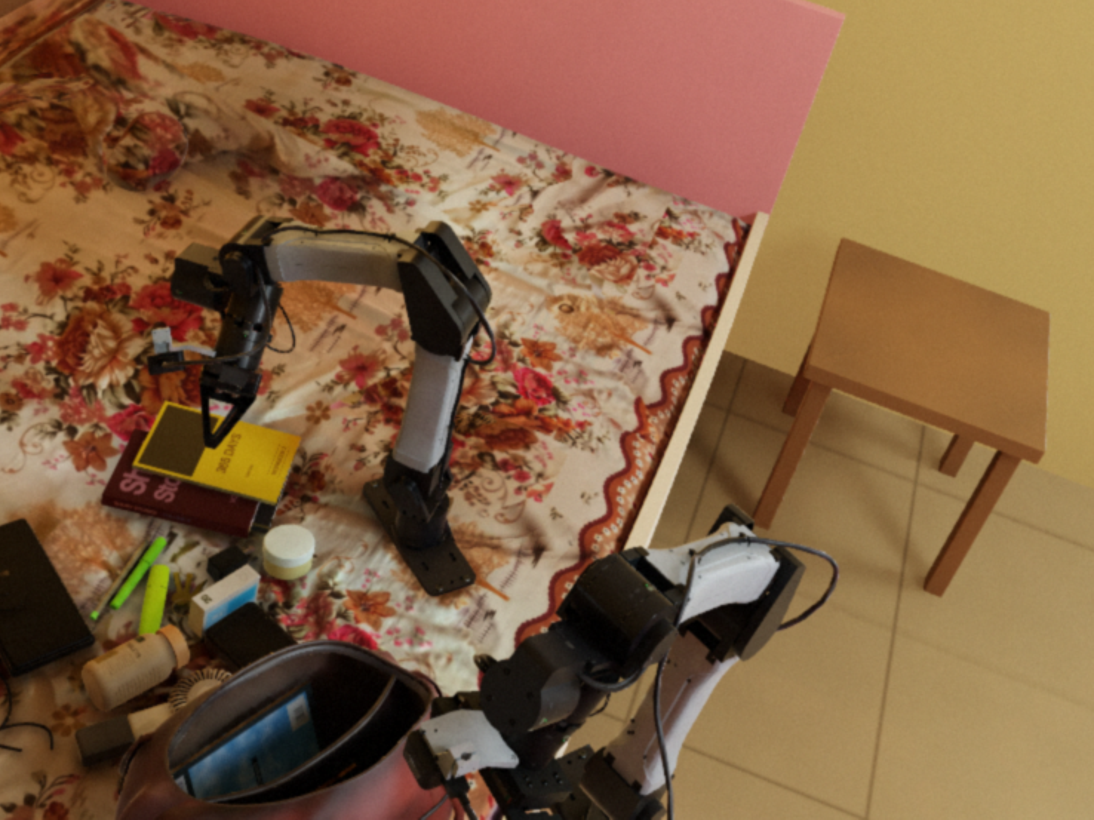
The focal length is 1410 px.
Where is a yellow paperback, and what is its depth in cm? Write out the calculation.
Pixel: (270, 453)
Edge pixels: (148, 434), (287, 471)
Size in pixels = √((287 - 148)² + (471 - 434)²) = 144 px
Real size ≈ 18.3 cm
Depth = focal length · real size / size in pixels = 1410 · 18.3 / 144 = 179.2 cm
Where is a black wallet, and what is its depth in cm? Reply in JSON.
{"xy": [2, 558], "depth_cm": 162.1}
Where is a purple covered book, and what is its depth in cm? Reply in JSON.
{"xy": [128, 491], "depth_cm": 174.1}
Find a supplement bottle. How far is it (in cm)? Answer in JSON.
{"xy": [129, 679], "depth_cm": 152.1}
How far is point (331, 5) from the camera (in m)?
2.645
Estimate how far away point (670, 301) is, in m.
2.340
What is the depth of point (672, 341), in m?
2.259
